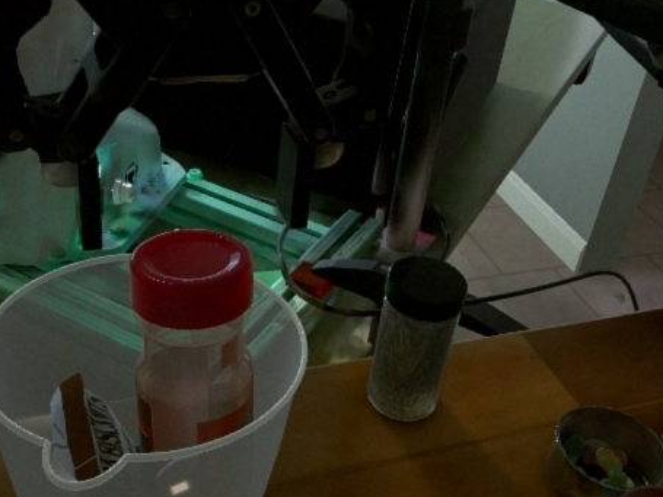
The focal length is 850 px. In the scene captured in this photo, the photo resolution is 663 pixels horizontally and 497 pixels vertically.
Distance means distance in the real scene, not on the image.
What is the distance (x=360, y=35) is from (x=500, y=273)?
1.962 m

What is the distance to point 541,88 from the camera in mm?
1220

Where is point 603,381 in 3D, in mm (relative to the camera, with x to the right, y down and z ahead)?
(177, 86, 557)

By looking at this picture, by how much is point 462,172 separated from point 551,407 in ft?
1.609

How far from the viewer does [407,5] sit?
0.946 feet

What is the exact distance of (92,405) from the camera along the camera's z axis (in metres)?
0.418

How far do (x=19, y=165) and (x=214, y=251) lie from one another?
34.0 cm

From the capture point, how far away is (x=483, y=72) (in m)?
1.046

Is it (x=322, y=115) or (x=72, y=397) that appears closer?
(x=322, y=115)

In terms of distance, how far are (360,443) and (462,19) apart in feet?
1.230

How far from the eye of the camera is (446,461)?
485 mm

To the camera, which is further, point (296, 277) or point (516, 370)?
point (296, 277)

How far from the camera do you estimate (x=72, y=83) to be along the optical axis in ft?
0.948

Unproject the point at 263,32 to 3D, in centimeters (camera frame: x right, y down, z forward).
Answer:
(-2.2, -6.9, 27.2)

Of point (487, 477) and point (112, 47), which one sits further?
point (487, 477)

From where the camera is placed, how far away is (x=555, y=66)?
1298 millimetres

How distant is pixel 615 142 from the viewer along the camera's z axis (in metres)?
2.069

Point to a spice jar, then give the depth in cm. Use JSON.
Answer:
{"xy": [416, 370], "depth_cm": 48.2}
